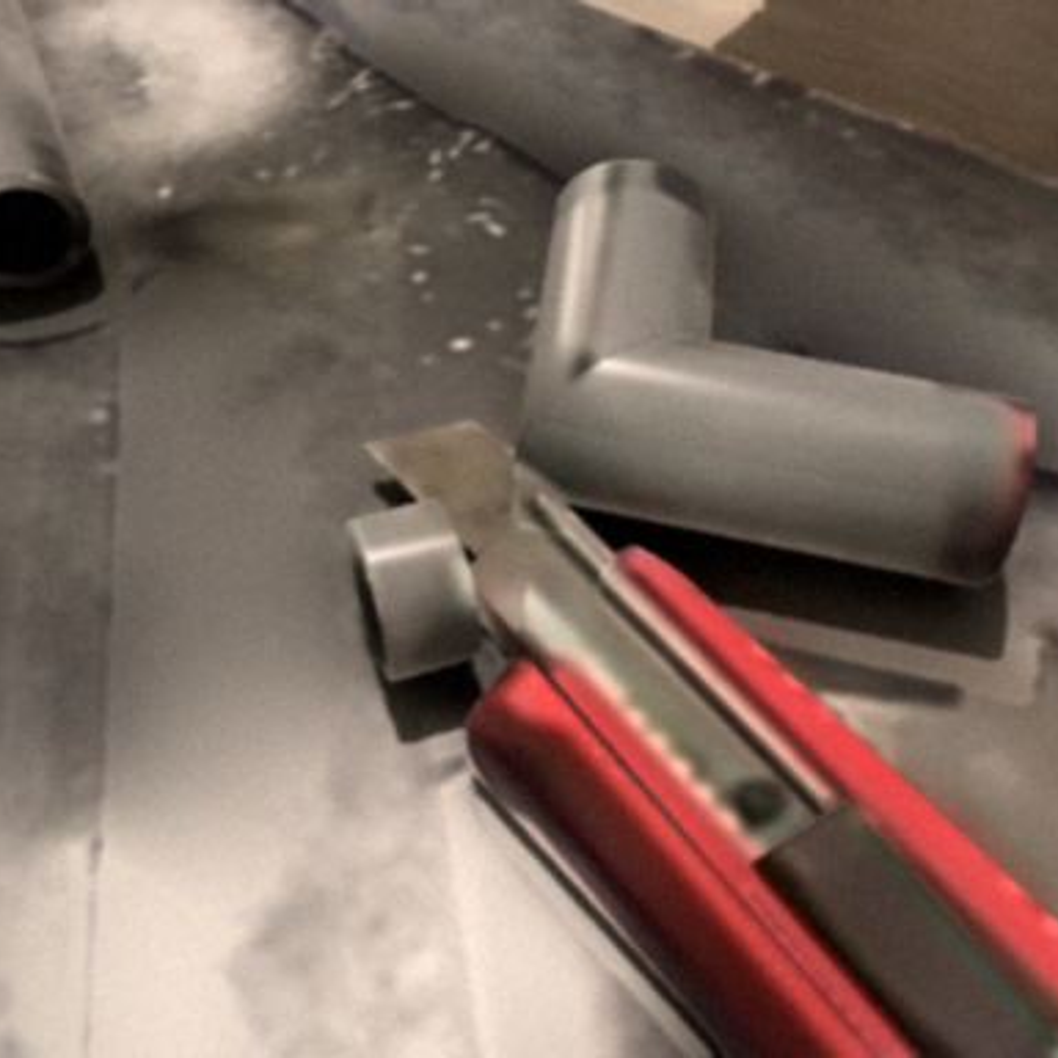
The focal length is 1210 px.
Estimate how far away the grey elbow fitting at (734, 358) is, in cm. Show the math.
Actual span ≈ 6.8 cm
Opposite edges: (537, 318), (1035, 420)
Span in the image = √((1035 - 537)² + (420 - 318)²) = 508 px
Depth = focal length × actual span / span in the image = 1210 × 6.8 / 508 = 16.2 cm
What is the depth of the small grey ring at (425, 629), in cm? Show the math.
Actual span ≈ 2.0 cm
Opposite edges: (393, 510), (438, 667)
Span in the image = √((438 - 393)² + (667 - 510)²) = 163 px
Depth = focal length × actual span / span in the image = 1210 × 2.0 / 163 = 14.8 cm
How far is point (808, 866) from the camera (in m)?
0.133
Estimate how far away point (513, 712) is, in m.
0.147
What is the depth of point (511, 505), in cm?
17.2
